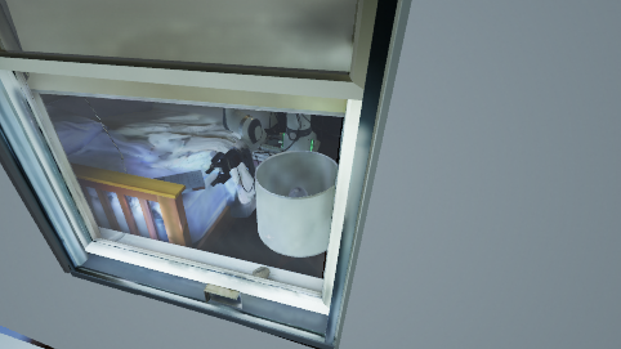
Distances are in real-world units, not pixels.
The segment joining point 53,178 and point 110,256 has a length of 32.4 centimetres.
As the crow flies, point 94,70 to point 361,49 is 51.8 centimetres.
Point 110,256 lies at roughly 95.5 centimetres from the camera.
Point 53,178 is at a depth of 80.1 centimetres.
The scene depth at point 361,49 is 45.5 centimetres.
